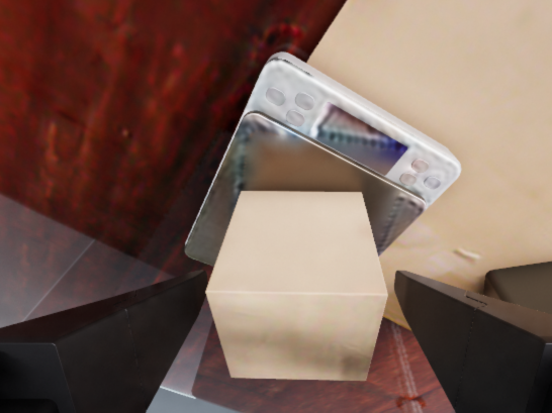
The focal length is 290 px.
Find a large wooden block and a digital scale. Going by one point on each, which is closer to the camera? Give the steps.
Large wooden block: pixel (290, 316), depth ≈ 10.2 cm
Digital scale: pixel (338, 134), depth ≈ 13.0 cm
Compare the depths: 10.2 < 13.0
Closer: large wooden block
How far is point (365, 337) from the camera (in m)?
0.108
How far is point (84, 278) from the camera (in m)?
0.226
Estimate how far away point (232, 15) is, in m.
0.125
